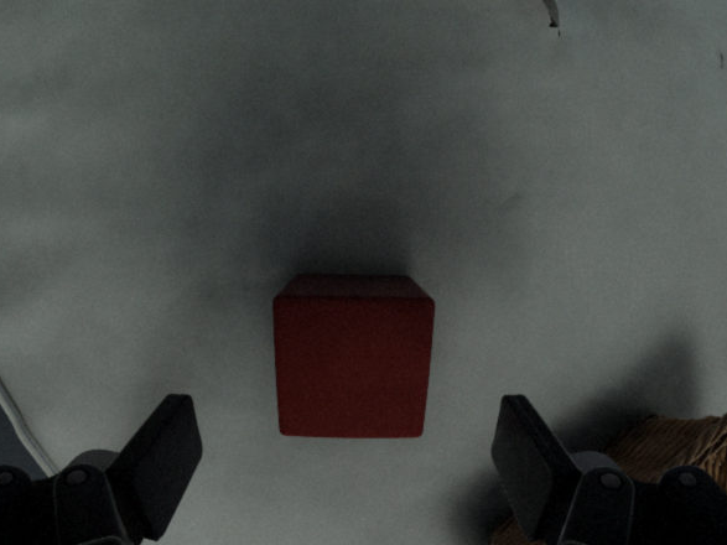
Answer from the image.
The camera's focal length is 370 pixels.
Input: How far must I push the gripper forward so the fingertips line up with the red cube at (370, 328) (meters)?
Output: Close to 0.008 meters.
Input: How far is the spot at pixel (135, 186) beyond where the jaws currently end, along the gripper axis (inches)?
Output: Looks like 2.3 inches.
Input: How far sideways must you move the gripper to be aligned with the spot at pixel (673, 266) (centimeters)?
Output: Just about 18.9 centimeters to the right.
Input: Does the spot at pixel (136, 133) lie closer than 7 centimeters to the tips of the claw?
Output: No
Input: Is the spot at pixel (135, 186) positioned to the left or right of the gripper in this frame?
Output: Going by the photo, left.
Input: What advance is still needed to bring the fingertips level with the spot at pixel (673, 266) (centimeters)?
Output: Looks like 5.8 centimeters.
